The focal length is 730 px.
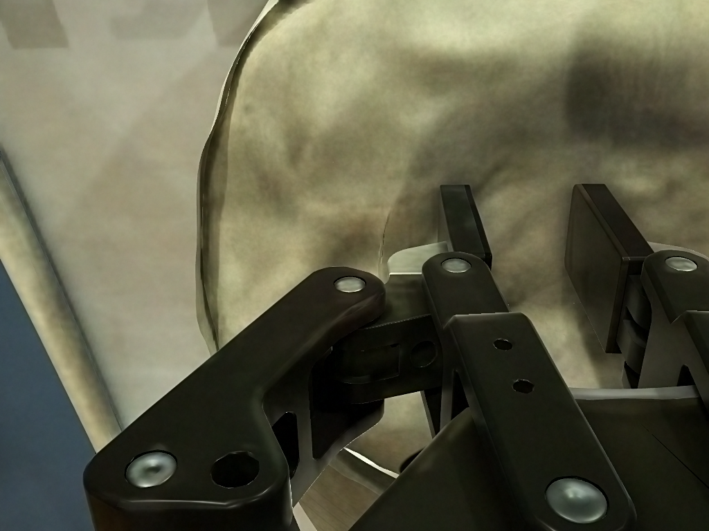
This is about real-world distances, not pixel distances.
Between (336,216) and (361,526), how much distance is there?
0.340 feet

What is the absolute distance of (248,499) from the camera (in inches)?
3.17

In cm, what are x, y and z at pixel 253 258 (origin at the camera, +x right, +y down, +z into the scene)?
(-2.5, -0.2, 18.1)

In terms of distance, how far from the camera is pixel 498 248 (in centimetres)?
17.8

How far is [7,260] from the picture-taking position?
0.327 meters

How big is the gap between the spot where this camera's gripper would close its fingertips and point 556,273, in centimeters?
1.8

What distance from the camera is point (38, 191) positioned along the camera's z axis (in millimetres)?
320

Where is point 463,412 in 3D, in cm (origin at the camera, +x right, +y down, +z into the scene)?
(1.4, 2.0, 9.8)

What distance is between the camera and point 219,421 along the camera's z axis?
9.2 cm

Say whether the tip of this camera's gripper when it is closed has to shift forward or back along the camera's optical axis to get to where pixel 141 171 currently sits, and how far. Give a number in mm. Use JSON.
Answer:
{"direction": "forward", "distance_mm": 140}

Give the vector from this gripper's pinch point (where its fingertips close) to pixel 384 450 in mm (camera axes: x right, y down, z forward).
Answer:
(-30, 57, 20)

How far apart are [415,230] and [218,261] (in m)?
0.050

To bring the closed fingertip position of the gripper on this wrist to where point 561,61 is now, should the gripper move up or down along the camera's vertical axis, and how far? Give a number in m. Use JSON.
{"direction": "up", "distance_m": 0.031}

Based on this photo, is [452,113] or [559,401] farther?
[452,113]

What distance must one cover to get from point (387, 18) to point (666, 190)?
0.236ft

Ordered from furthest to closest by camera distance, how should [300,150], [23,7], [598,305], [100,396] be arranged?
1. [100,396]
2. [23,7]
3. [300,150]
4. [598,305]

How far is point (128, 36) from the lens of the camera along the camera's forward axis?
0.269 m

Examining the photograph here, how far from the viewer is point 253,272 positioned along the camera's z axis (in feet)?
0.599

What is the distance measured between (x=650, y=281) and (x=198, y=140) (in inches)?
8.55

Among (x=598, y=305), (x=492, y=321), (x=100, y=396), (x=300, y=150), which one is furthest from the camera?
(x=100, y=396)

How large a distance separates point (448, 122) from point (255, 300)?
0.214 feet

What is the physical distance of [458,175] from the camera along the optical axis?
0.168 meters

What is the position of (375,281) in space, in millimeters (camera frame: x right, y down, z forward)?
(4, 3, 122)

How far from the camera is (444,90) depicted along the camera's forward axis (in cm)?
15.5

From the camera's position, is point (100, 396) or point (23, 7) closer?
point (23, 7)

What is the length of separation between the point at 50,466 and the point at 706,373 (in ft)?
2.793
